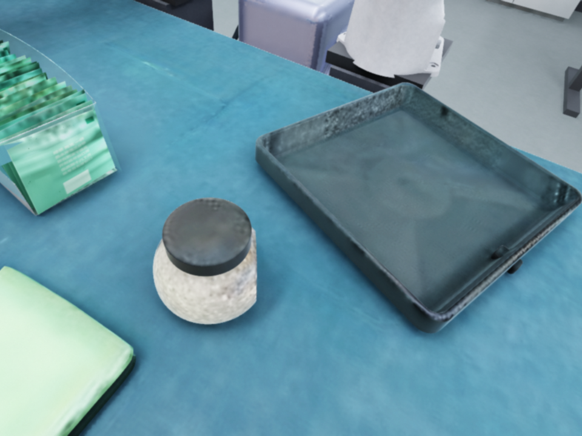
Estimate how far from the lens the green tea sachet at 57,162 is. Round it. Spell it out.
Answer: Thirty-five centimetres
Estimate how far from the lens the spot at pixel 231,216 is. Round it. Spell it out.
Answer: Twenty-eight centimetres
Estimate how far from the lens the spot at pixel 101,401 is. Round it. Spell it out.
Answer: Twenty-six centimetres
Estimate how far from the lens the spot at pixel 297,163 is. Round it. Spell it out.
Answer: Forty-five centimetres
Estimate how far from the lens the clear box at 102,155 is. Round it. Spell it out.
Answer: Thirty-eight centimetres
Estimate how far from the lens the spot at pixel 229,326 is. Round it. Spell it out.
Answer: Thirty-one centimetres
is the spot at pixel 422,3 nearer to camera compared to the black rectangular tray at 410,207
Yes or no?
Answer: No
